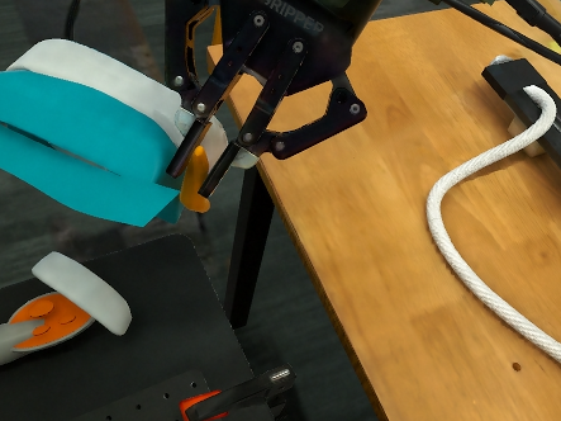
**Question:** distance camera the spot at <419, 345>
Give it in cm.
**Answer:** roughly 62.2 centimetres

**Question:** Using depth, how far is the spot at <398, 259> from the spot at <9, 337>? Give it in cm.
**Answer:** roughly 39.1 centimetres

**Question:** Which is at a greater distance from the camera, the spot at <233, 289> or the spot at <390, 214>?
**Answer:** the spot at <233, 289>

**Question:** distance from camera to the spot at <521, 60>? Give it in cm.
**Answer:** roughly 81.9 centimetres

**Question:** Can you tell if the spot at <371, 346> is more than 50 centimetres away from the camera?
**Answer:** yep

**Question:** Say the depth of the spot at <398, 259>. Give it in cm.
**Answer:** roughly 67.7 centimetres

